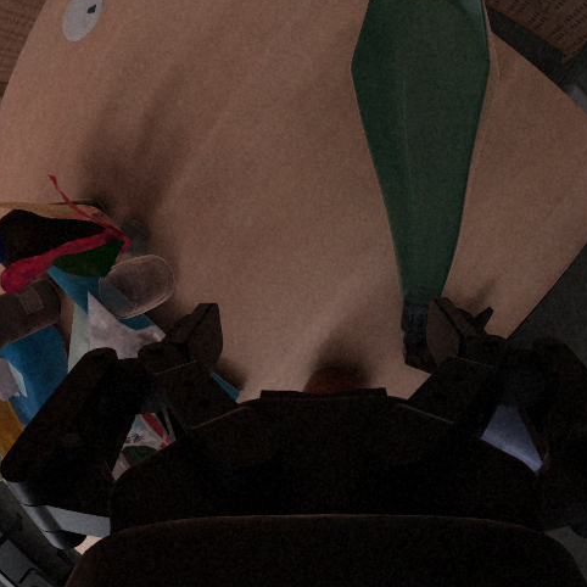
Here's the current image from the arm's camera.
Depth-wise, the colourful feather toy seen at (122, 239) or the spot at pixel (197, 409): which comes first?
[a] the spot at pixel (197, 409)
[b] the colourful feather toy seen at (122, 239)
a
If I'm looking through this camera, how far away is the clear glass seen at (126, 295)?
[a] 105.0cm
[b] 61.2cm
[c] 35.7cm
c
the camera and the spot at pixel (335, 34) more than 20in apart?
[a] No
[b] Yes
a
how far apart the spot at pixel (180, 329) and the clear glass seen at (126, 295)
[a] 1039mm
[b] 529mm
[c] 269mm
c
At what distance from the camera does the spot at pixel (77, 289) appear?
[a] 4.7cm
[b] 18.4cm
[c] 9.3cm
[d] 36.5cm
d
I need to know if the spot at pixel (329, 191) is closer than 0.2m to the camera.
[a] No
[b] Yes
a
